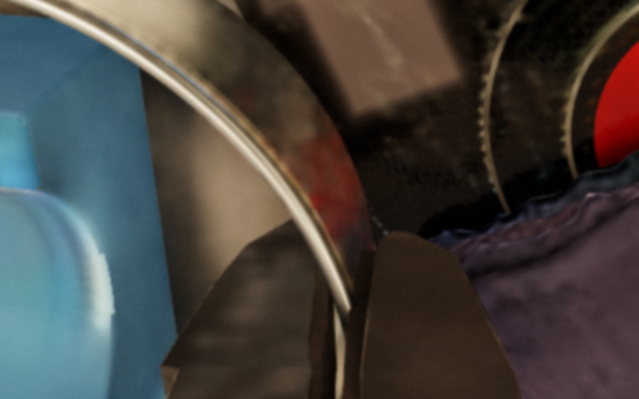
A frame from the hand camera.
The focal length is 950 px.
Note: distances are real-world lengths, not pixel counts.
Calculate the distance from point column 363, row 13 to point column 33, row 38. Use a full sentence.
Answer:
The distance from point column 363, row 13 to point column 33, row 38 is 6.4 cm.
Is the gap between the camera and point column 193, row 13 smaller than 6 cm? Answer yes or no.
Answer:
No
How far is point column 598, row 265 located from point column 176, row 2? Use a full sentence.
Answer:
Point column 598, row 265 and point column 176, row 2 sit about 8.8 cm from each other.
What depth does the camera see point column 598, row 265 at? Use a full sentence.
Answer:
In camera coordinates, point column 598, row 265 has a depth of 16.1 cm.
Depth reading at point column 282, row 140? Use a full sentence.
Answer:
In this image, the depth of point column 282, row 140 is roughly 11.2 cm.
